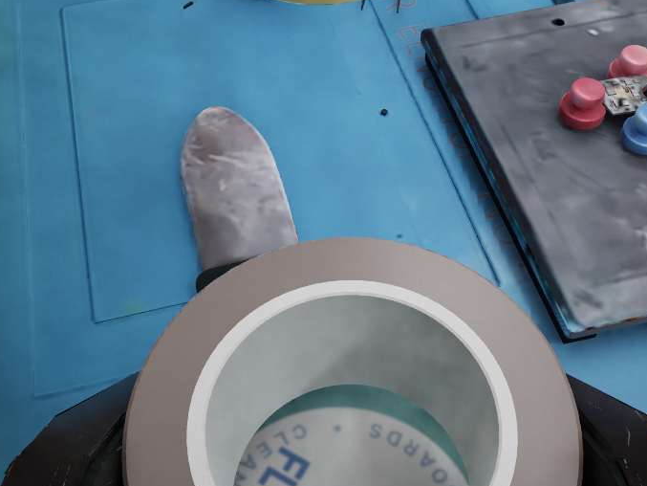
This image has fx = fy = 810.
the depth at the spot at (505, 443)? 85mm
In this image, which is closer: the tape roll at pixel (502, 423) or the spot at (220, 222)? The tape roll at pixel (502, 423)
For this image, determine the depth of the red knob at pixel (628, 63). 254mm
Would you say the blue knob at pixel (642, 130) lies more than 340mm from where the camera is? Answer yes or no. No
How far is it from the tape roll at pixel (502, 423) over to the spot at (145, 121)? 218mm
i need the depth for the spot at (146, 121) 279mm
